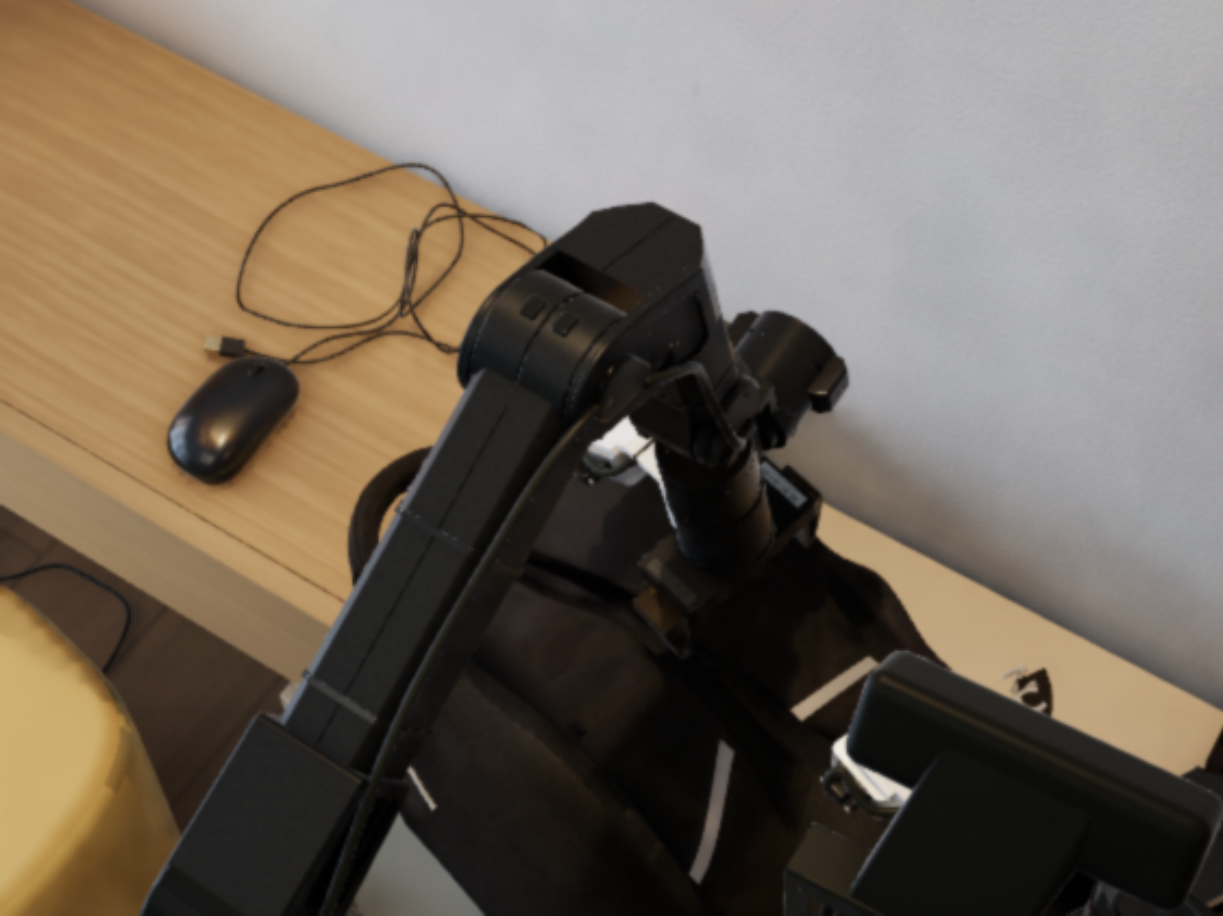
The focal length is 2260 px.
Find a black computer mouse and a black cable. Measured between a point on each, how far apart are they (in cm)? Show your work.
Black computer mouse: pixel (236, 403), depth ≈ 162.4 cm
Black cable: pixel (216, 344), depth ≈ 168.2 cm
Offset across the image ≈ 5.1 cm
Depth offset = 168.2 − 162.4 = 5.8 cm
Straight-line distance = √(offset across the image² + depth offset²) = √(5.1² + 5.8²) = 7.7 cm
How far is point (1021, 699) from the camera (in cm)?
151.8
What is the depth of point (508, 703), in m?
1.443
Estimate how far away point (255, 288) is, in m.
1.728
